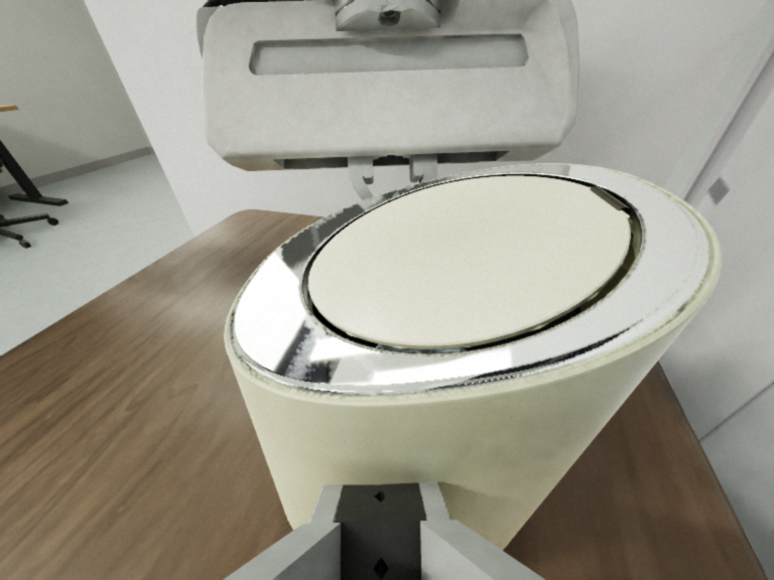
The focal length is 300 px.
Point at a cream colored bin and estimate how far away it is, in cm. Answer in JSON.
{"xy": [480, 449], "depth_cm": 6.8}
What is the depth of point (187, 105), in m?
0.476
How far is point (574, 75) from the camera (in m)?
0.154
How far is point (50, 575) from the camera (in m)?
0.164
